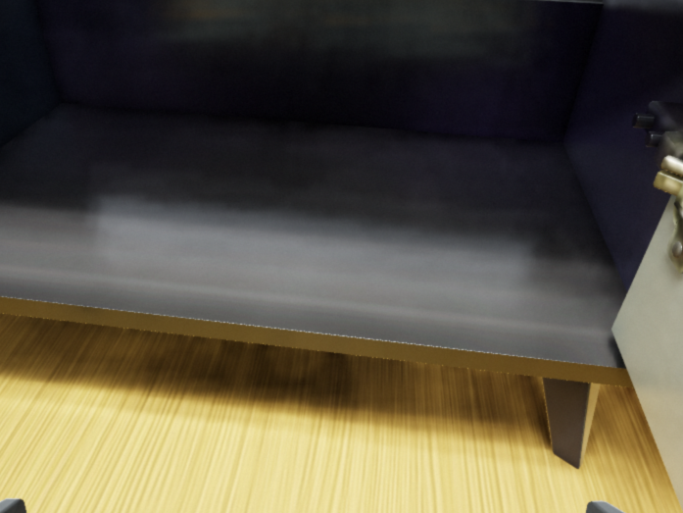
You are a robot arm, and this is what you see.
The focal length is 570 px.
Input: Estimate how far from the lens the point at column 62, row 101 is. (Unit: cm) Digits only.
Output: 58.9
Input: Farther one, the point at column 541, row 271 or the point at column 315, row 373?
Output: point at column 315, row 373
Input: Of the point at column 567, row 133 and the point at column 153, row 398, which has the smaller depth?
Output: point at column 153, row 398
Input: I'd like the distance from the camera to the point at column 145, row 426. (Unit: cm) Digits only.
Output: 42.3
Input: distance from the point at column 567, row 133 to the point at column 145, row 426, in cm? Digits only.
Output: 44.5
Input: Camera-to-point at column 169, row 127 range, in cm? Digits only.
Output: 55.2
